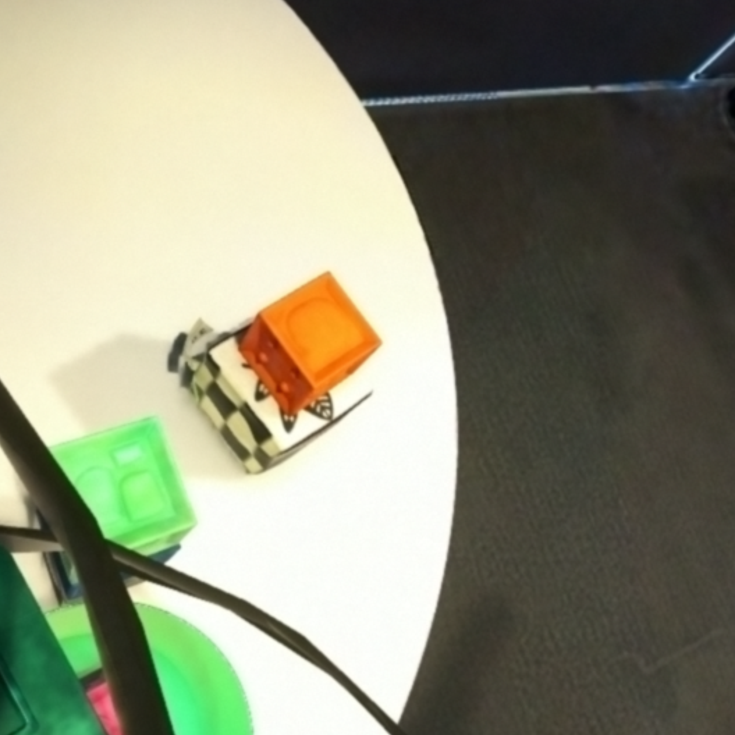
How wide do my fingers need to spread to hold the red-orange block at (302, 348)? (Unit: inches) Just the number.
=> 2.9
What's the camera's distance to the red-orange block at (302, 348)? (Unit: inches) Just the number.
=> 17.0
